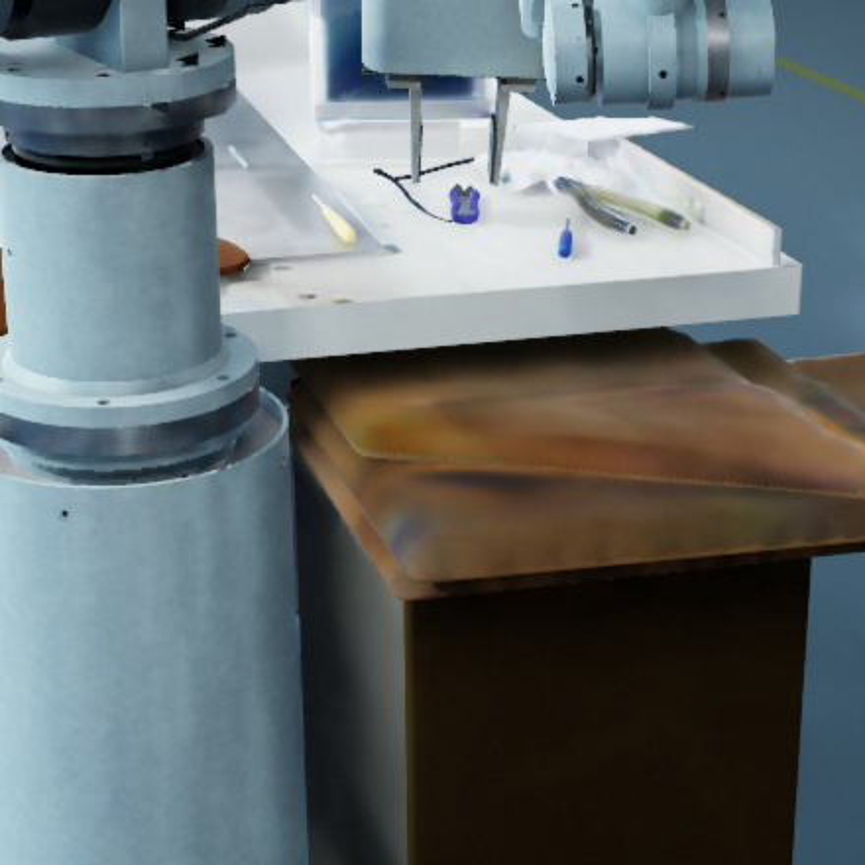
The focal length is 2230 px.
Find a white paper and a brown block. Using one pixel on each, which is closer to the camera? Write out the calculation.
White paper: at (569, 130), depth: about 199.2 cm
Brown block: at (405, 508), depth: about 153.4 cm
Depths: 153.4 < 199.2
Closer: brown block
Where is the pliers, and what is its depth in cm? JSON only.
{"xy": [594, 199], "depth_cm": 186.8}
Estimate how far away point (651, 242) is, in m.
1.803
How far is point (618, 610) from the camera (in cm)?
164.1
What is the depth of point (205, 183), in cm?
103.6
